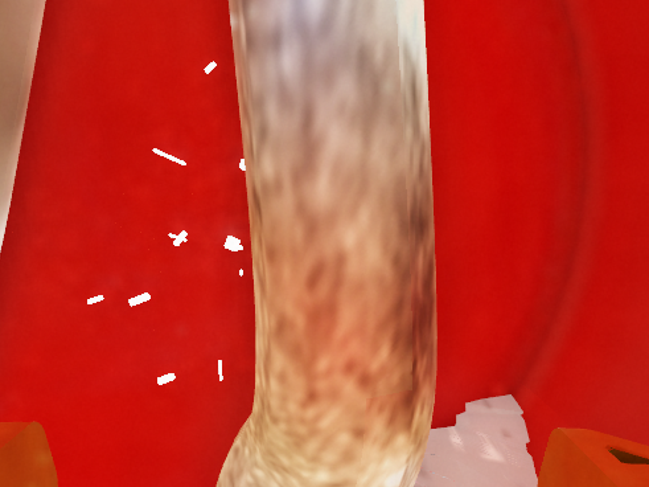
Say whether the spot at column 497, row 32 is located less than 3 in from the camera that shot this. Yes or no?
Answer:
no
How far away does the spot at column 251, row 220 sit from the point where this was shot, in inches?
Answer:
5.1
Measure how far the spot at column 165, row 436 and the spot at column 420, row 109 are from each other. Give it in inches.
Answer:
4.1
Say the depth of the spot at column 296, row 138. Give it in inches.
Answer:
4.5
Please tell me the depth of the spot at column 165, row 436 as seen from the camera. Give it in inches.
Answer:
6.5
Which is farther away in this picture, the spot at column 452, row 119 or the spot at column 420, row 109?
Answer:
spot at column 452, row 119
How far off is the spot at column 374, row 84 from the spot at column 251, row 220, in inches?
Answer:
1.4
